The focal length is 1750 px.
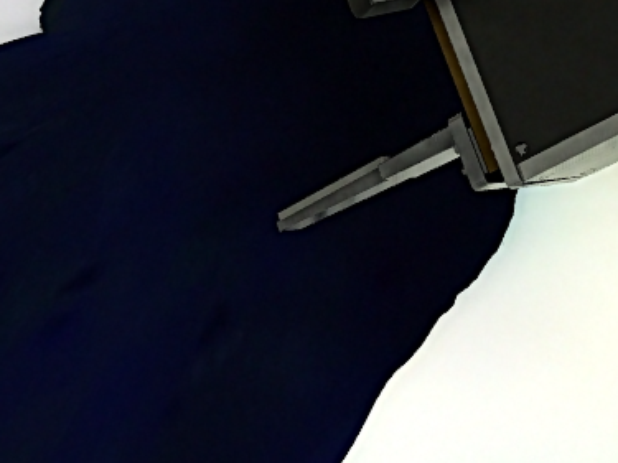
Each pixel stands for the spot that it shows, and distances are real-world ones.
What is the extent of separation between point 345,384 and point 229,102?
13.0 centimetres

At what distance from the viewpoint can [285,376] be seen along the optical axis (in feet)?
2.374

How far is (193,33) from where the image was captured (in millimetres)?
752

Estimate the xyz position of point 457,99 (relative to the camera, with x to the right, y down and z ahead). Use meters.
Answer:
(0.064, -0.057, 0.763)

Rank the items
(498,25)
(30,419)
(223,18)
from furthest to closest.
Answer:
(223,18), (30,419), (498,25)

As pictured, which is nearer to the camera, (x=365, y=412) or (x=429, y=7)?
(x=429, y=7)

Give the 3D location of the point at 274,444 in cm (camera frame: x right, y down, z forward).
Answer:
(-1.4, 8.7, 71.7)

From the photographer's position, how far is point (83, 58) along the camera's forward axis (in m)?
0.744

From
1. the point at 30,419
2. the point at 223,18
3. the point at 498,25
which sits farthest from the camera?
the point at 223,18

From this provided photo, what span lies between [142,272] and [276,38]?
119 mm

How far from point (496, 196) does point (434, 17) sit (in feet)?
0.602

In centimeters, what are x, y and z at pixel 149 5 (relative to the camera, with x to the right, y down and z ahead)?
(-6.9, -9.8, 75.5)

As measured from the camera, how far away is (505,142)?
0.568m

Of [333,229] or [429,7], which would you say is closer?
[429,7]

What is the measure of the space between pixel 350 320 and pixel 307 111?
0.092 meters

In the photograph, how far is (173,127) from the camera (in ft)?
2.427

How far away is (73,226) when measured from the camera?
2.376 ft

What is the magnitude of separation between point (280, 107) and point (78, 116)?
0.284 ft

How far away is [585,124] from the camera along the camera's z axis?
548mm

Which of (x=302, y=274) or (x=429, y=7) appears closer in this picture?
(x=429, y=7)

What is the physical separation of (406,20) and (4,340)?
22.3cm

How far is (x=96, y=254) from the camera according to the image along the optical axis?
72.3cm

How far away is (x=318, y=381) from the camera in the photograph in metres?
0.725
